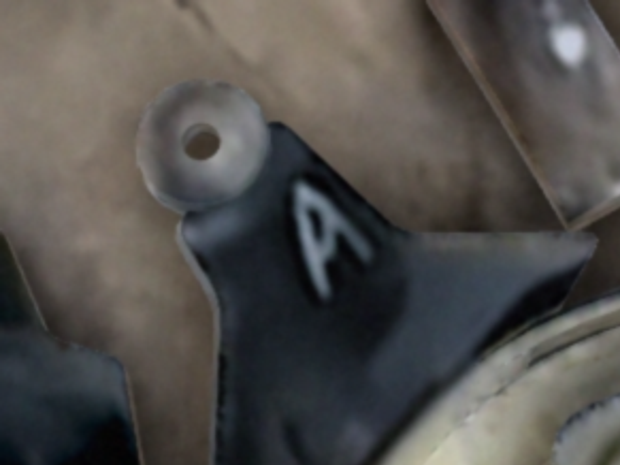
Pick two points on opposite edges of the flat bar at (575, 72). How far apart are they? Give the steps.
Actual span ≈ 1.9 cm
Edge pixels: (500, 119), (617, 47)
Span in pixels = √((617 - 500)² + (119 - 47)²) = 137 px
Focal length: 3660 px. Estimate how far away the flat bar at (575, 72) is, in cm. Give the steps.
Depth = focal length · actual span / span in pixels = 3660 · 1.9 / 137 = 50.8 cm
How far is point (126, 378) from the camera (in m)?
0.499
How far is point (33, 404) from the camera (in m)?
0.497
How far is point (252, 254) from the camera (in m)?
0.483
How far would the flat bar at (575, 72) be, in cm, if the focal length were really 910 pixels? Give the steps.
Depth = focal length · actual span / span in pixels = 910 · 1.9 / 137 = 12.6 cm
